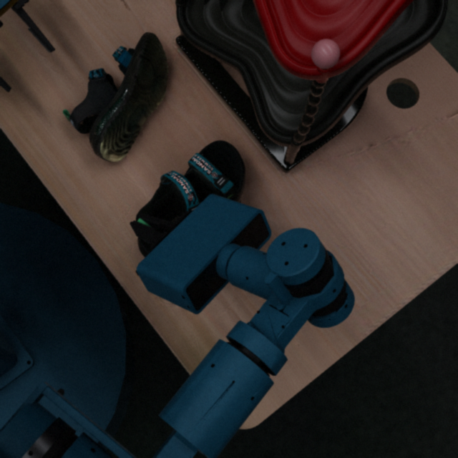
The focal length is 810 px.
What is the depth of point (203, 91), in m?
1.20
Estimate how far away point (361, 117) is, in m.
1.20
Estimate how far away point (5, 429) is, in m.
0.71
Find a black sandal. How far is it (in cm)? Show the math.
Location: (150, 59)
Edge pixels: (89, 140), (158, 38)
Apparent span = √((158 - 89)² + (140 - 38)²) = 123 px
Actual span ≈ 17.7 cm
Depth = focal length · actual span / apparent span = 810 · 17.7 / 123 = 116.6 cm
